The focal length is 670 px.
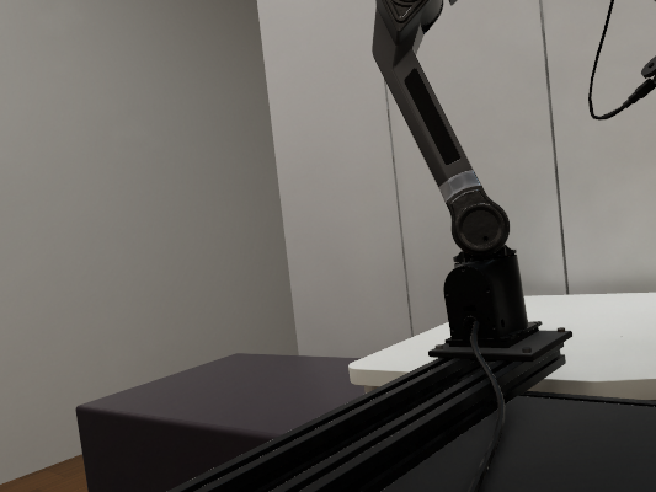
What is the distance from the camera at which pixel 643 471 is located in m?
0.447

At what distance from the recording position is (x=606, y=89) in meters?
1.289

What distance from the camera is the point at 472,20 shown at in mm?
1448

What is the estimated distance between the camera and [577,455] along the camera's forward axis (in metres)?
0.487

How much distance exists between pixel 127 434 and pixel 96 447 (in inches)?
5.30

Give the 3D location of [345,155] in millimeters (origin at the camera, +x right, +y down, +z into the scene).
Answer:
(45, -233, 1713)

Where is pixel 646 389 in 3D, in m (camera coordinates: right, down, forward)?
(0.355, 0.160, 0.738)

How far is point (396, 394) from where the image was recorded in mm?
628

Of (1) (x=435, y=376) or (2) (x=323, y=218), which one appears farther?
(2) (x=323, y=218)

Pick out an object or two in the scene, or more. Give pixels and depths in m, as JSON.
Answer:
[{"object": "black wires", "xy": [494, 383], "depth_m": 0.612}]

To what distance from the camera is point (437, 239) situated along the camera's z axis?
5.146ft

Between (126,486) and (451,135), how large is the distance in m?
1.070

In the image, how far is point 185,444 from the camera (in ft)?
4.124

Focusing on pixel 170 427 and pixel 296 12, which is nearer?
pixel 170 427

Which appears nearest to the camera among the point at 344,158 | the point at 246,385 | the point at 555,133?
the point at 555,133

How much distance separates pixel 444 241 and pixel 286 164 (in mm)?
532

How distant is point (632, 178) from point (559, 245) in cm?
19.6

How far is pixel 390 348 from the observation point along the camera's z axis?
1.080m
